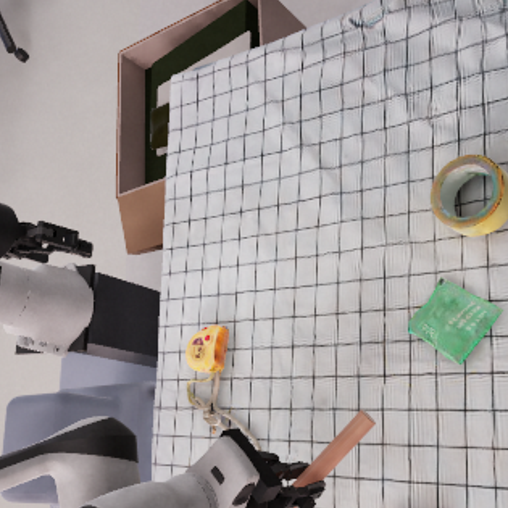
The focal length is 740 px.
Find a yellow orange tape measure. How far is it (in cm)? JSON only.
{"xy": [208, 358], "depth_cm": 118.7}
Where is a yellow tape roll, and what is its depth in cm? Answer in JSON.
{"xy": [452, 178], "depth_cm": 101.1}
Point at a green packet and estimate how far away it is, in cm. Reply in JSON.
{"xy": [458, 324], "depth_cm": 97.9}
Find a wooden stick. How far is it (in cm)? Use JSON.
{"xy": [365, 420], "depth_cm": 95.8}
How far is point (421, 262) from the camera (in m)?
1.047
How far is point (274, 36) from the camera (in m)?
1.668
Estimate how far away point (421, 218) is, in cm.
106.1
